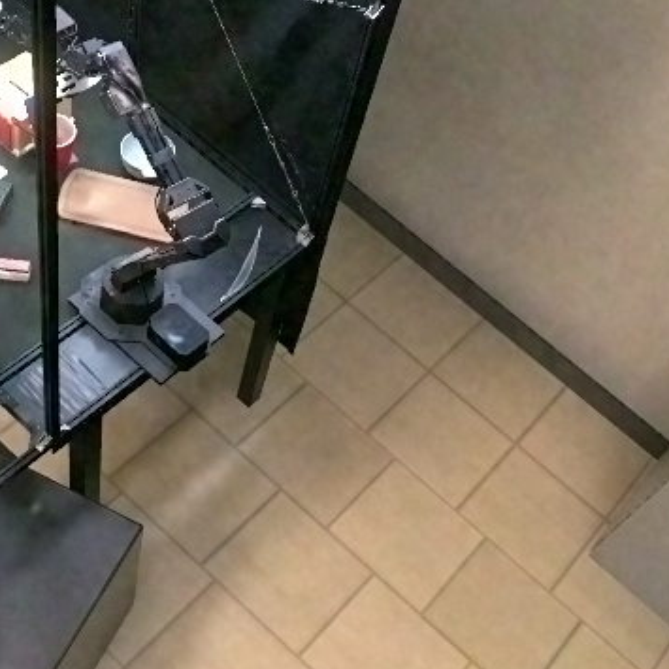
Which of pixel <472, 402> and pixel <112, 328> is at the greater distance from the camera? pixel <472, 402>
How far into the scene is pixel <125, 458>, counting from the camera, in cm? Number only. 284
Which is farther away in this picture, pixel <509, 125> or pixel <170, 374>? pixel <509, 125>
Compute the depth of pixel <489, 259> in camera coordinates. (Unit: cm) Number only. 319
Could you check if pixel <511, 266> is closer to the camera than 200cm? no
